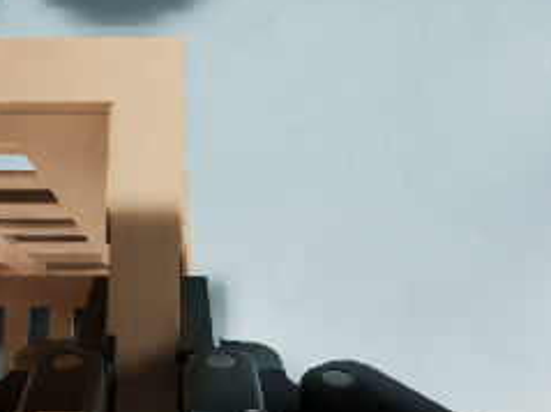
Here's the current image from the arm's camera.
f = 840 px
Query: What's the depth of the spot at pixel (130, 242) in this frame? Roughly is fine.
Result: 15 centimeters.
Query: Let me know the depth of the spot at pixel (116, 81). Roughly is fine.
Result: 16 centimeters.
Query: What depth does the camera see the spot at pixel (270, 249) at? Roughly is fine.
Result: 46 centimeters.
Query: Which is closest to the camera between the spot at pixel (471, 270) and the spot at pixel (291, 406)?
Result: The spot at pixel (291, 406).
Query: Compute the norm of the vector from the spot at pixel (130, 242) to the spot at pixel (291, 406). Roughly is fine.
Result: 4 centimeters.
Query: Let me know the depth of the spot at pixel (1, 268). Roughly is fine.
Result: 40 centimeters.
